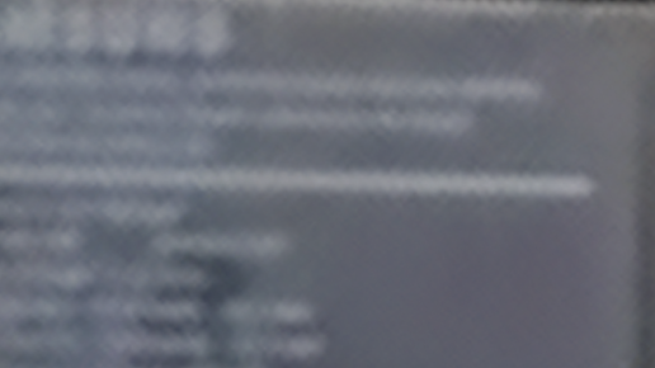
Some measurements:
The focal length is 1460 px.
For this image, determine the depth of pixel <317, 118>. (in cm)

11.5

For this image, determine the depth of pixel <156, 128>. (in cm)

11.5

For this image, determine the depth of pixel <90, 353>. (in cm)

11.3

